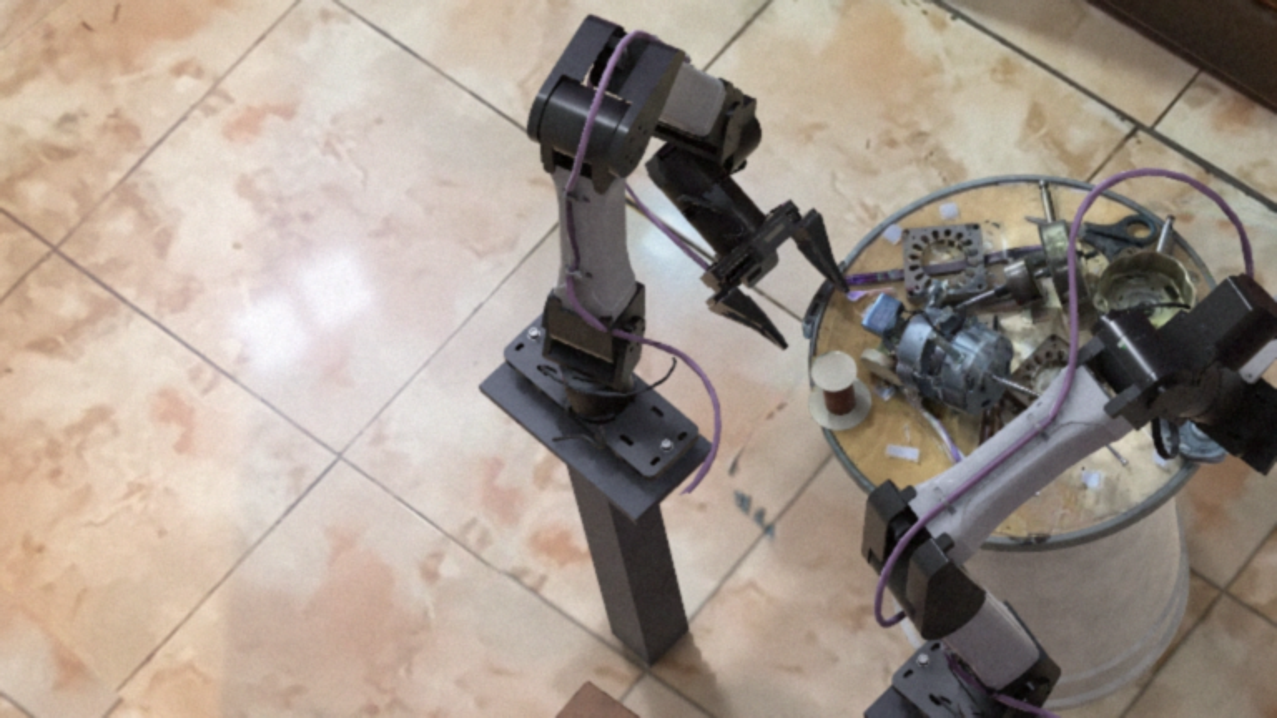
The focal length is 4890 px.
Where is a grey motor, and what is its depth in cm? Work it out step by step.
Location: (961, 369)
Edge pixels: (876, 299), (992, 405)
Size in pixels = sqrt((992 - 876)^2 + (405 - 299)^2) = 157 px
Physical size ≈ 14.4 cm
Distance = focal length * physical size / size in pixels = 4890 * 14.4 / 157 = 448.5 cm
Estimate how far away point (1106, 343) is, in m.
3.903
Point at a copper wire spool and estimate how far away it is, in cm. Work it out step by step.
Location: (838, 396)
Edge pixels: (811, 390), (867, 390)
Size in pixels = 867 - 811 = 56 px
Physical size ≈ 5.2 cm
Distance = focal length * physical size / size in pixels = 4890 * 5.2 / 56 = 454.1 cm
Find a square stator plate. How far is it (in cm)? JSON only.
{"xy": [915, 293], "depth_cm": 454.4}
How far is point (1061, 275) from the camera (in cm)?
447.5
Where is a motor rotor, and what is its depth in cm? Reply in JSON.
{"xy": [1021, 283], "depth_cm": 451.0}
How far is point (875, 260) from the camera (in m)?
4.587
